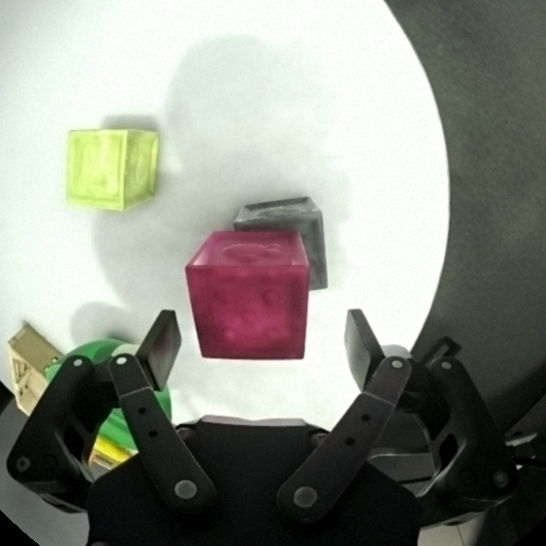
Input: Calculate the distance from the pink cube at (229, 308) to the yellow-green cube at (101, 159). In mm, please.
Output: roughly 130 millimetres
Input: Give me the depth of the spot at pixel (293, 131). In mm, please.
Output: roughly 178 millimetres
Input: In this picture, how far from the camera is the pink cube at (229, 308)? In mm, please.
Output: roughly 121 millimetres
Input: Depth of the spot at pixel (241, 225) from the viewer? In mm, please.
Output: roughly 155 millimetres
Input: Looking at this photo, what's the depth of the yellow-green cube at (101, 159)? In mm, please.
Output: roughly 136 millimetres
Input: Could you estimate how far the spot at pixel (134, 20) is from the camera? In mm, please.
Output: roughly 126 millimetres
